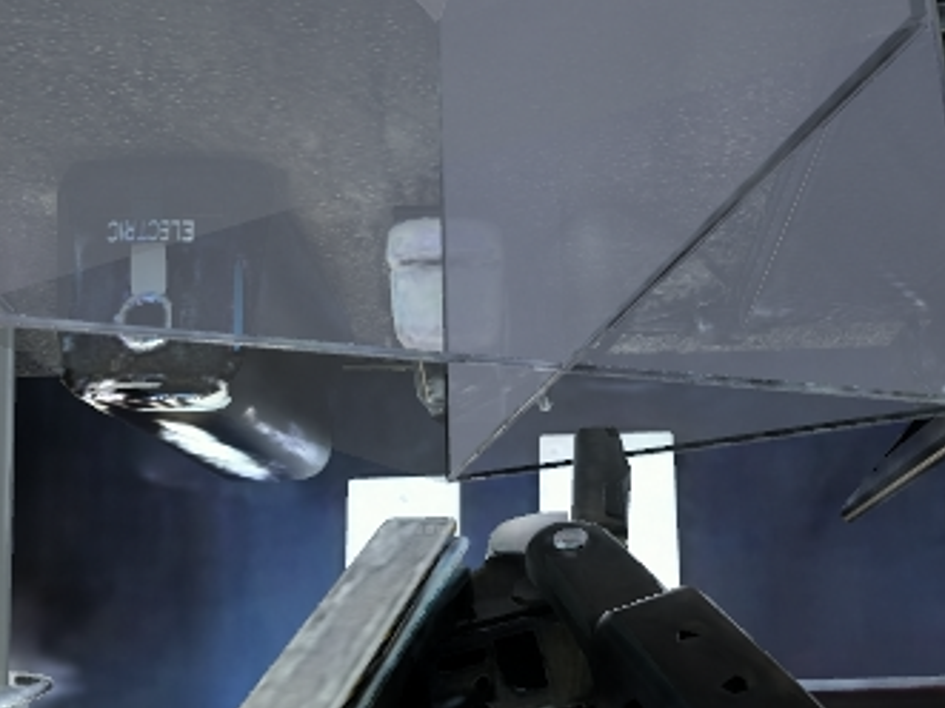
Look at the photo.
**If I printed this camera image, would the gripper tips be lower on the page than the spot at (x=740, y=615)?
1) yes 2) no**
2

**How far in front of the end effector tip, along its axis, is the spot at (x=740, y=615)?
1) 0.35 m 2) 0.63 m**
1

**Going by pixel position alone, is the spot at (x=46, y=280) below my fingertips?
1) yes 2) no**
2

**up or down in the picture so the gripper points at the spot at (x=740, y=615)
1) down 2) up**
1

